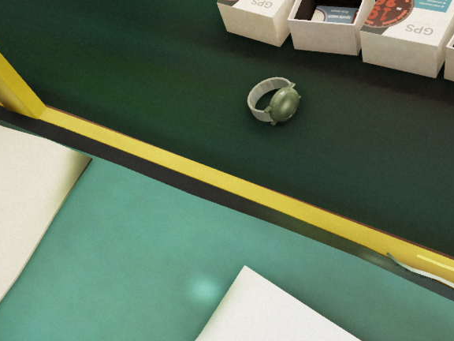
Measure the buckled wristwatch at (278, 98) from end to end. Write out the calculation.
Physical size ≈ 6.5 cm
Opposite edges: (252, 112), (295, 90)
Apparent size = √((295 − 252)² + (112 − 90)²) = 48 px
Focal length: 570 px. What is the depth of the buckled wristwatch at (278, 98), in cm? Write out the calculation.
Distance = focal length × physical size / apparent size = 570 × 6.5 / 48 = 77.2 cm
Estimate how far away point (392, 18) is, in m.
0.744
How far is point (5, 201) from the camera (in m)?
0.876
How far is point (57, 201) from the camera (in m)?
0.842
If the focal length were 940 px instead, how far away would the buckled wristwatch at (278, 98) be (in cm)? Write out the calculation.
Distance = focal length × physical size / apparent size = 940 × 6.5 / 48 = 127.3 cm
